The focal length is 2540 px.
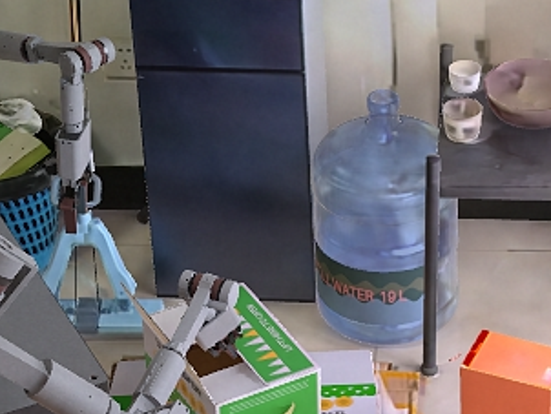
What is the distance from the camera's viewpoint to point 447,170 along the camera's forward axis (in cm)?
448.2

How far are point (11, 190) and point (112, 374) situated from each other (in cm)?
42.5

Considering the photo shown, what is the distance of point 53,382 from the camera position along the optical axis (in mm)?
3826

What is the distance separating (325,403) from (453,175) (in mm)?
470

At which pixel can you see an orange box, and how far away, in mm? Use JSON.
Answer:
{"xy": [517, 407], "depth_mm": 4226}

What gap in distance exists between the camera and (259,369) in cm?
443.0

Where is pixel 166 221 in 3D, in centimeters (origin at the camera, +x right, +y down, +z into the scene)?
(-20.5, 2.8, 481.3)

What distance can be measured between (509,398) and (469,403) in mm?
78

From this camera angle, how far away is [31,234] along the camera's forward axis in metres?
4.930

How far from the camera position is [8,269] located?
12.187 ft

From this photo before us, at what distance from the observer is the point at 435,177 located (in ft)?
14.508

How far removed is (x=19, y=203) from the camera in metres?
4.869

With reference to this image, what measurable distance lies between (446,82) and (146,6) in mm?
588

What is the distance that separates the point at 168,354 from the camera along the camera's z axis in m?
4.068

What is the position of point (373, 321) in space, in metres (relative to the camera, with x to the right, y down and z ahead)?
(0.181, 0.214, 4.716)
